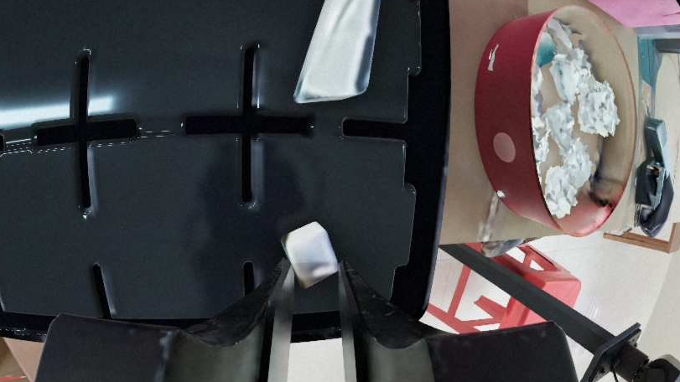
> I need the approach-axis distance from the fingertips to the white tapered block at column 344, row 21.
5 cm more.
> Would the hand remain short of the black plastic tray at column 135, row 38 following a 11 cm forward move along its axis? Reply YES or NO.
NO
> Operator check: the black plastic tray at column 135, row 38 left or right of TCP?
Pretty sure it's left.
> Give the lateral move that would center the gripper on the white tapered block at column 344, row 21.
Estimate: 1 cm right.
